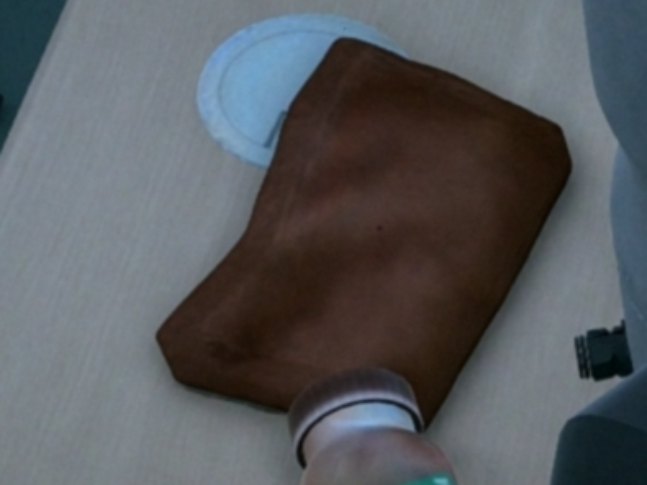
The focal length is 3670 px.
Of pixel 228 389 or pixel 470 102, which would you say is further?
pixel 470 102

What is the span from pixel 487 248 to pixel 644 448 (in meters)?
0.593

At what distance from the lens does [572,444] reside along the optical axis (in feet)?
1.762

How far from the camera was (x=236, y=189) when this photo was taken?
44.92 inches

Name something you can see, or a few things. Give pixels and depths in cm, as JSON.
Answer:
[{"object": "brown pouch", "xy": [354, 208], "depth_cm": 111.7}]

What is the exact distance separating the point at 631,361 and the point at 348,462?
0.333m

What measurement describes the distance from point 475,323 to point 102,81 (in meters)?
0.161

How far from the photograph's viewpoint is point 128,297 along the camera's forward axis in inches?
43.76

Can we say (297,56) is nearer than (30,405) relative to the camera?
No

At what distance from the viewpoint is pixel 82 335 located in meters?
1.101

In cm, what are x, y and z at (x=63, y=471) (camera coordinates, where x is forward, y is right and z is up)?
(106.7, -7.6, -6.6)

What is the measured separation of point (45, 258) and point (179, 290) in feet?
0.143

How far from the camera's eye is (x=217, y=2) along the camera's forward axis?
119.7 cm

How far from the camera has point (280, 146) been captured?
1143mm

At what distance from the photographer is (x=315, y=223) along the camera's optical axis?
1.114m

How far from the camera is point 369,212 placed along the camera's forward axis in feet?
3.661

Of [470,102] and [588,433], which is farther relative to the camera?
[470,102]

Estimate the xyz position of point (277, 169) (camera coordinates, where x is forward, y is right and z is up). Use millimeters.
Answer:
(1135, -14, 23)
